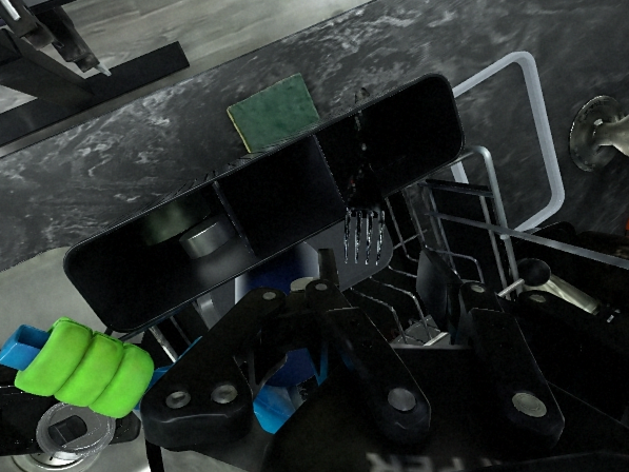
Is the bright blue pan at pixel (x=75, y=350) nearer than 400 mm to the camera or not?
yes
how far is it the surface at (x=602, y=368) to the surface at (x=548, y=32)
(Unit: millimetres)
Estimated: 476 mm.
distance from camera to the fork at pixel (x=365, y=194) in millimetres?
Somewhere near 226 mm.
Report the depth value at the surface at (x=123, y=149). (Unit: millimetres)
Around 323 mm.
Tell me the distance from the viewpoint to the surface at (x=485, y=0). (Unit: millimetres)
Close to 394 mm.
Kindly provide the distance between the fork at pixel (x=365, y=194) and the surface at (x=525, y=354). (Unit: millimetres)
About 152 mm, straight-line.
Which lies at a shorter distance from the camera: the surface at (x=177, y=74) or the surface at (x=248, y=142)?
It looks like the surface at (x=248, y=142) is nearer.
